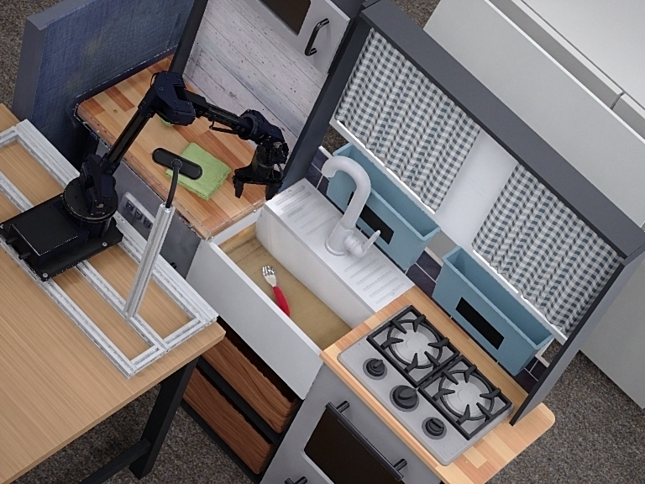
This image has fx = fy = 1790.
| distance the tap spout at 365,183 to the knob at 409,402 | 0.42 m. |
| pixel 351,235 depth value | 3.51 m. |
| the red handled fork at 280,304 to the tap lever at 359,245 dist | 0.20 m. |
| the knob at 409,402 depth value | 3.34 m. |
